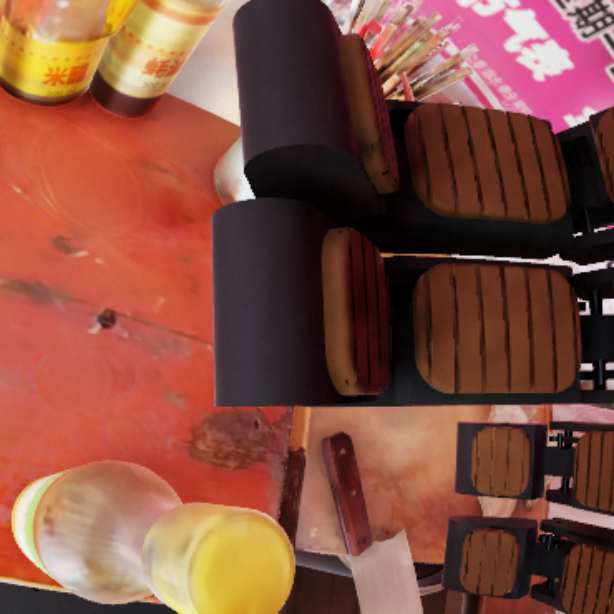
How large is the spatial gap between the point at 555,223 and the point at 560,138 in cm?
2.0

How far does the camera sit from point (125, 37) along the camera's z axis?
346 mm

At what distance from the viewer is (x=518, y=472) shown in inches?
4.64

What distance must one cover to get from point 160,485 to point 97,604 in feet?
2.375

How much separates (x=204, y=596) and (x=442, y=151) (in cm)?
10.0

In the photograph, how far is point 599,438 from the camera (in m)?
0.102

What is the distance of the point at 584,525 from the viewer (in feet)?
0.372

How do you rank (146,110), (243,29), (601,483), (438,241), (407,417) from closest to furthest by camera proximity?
(243,29)
(438,241)
(601,483)
(146,110)
(407,417)

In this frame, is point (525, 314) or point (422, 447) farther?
point (422, 447)

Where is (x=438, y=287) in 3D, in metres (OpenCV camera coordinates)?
(0.018, -0.003, 0.067)

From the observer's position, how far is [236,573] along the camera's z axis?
0.104m

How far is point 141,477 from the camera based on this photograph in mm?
177

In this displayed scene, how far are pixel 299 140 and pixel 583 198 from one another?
0.058m

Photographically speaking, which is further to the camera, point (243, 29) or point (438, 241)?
point (438, 241)

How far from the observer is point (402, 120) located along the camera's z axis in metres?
0.076

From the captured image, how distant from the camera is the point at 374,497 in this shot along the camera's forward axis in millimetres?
478

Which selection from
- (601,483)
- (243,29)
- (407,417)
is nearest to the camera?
(243,29)

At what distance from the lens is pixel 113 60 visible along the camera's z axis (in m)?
0.366

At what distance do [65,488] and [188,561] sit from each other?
0.323ft

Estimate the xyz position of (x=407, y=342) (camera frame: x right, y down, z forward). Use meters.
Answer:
(0.014, 0.005, 0.069)

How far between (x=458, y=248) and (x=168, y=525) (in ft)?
0.308

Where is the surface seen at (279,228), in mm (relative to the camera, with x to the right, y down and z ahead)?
(-2, -7, 47)
